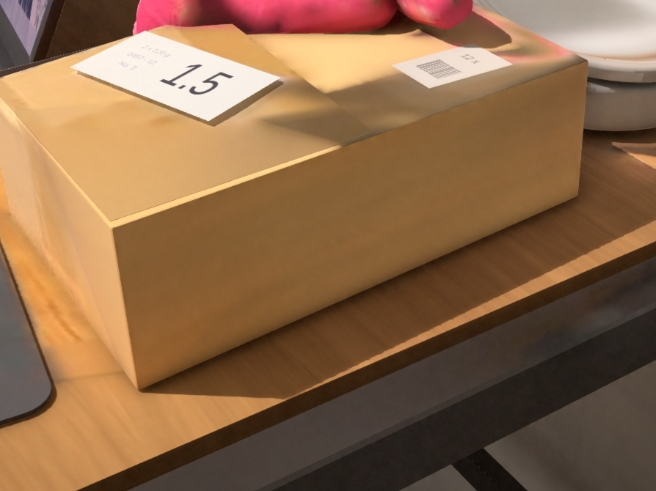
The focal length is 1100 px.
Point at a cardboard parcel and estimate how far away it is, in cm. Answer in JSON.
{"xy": [202, 213], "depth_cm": 35.8}
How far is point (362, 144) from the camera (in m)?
0.390
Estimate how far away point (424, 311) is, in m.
0.411
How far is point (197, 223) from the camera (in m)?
0.358
